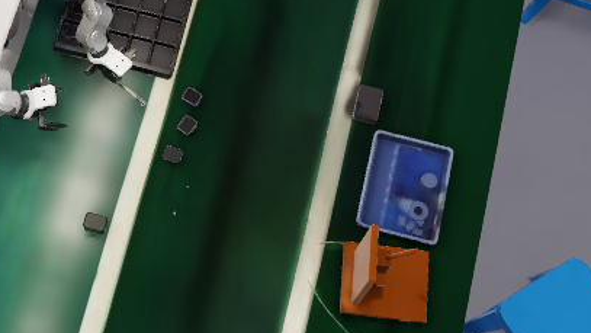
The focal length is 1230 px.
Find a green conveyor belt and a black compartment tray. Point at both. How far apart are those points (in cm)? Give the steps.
Green conveyor belt: at (276, 28), depth: about 320.1 cm
Black compartment tray: at (144, 12), depth: about 320.6 cm
Offset across the image: about 34.6 cm
Depth offset = 320.6 - 320.1 = 0.5 cm
Total distance = sqrt(offset across the image^2 + depth offset^2) = sqrt(34.6^2 + 0.5^2) = 34.6 cm
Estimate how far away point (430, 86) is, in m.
3.123
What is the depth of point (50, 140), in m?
3.091
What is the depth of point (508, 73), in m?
3.132
